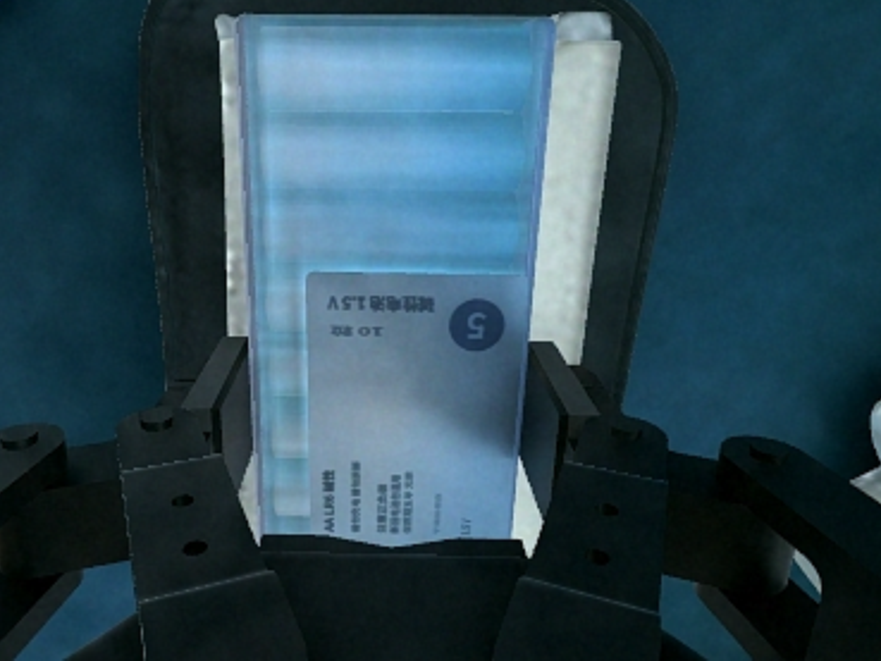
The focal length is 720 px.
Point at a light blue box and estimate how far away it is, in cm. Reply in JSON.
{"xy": [395, 184], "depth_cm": 12.7}
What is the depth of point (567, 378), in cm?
12.9
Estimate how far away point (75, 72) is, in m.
0.201
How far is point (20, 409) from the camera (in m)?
0.234
